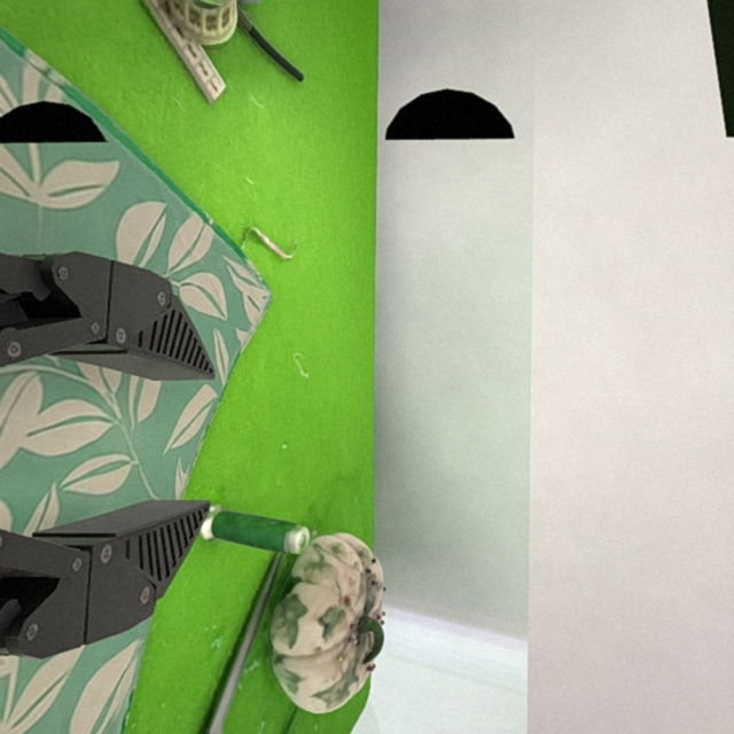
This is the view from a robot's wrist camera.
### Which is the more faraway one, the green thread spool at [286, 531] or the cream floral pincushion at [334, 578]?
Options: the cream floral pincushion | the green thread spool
the cream floral pincushion

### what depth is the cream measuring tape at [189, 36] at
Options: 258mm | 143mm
258mm

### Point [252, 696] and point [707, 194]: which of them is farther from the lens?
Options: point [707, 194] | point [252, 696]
point [707, 194]

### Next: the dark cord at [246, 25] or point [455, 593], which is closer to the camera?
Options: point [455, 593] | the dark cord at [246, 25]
the dark cord at [246, 25]

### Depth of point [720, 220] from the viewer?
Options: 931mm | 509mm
509mm

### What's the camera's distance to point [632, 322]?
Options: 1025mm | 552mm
552mm

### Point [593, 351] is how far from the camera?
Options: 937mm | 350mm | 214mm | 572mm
572mm

